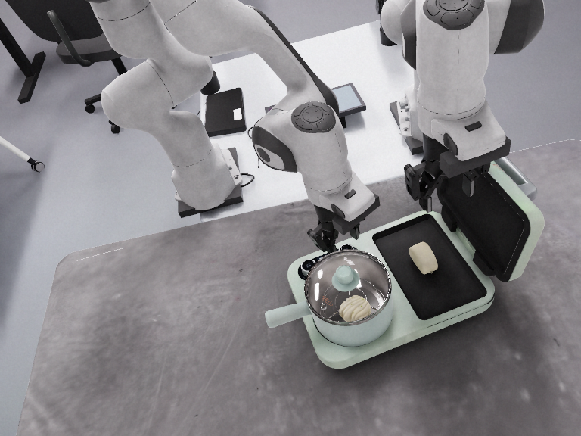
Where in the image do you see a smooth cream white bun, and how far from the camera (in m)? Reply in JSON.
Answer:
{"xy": [420, 253], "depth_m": 0.977}

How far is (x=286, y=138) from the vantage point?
0.815 metres

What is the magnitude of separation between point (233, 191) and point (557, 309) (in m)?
0.783

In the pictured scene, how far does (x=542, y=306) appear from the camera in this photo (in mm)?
950

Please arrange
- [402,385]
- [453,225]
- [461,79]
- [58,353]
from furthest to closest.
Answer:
1. [58,353]
2. [453,225]
3. [402,385]
4. [461,79]

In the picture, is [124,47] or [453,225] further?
[453,225]

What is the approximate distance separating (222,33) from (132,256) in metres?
0.693

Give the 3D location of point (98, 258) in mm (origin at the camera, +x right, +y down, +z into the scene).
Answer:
(-492, 104, 1283)

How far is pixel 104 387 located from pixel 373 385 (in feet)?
1.806

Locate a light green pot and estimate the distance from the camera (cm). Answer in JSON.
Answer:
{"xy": [370, 330], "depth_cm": 88.4}

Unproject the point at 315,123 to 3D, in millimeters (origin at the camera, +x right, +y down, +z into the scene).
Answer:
(38, -146, 774)

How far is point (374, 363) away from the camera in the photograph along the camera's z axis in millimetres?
946

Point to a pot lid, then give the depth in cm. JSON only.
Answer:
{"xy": [343, 291], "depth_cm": 87.5}

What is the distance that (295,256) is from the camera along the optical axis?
1.153 meters

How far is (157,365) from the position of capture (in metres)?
1.043

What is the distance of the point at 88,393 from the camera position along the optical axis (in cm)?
103.3

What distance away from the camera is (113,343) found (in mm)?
1102

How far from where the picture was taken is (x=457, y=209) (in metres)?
1.009

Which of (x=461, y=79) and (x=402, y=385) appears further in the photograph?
(x=402, y=385)

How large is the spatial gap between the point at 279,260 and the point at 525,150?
65.5cm
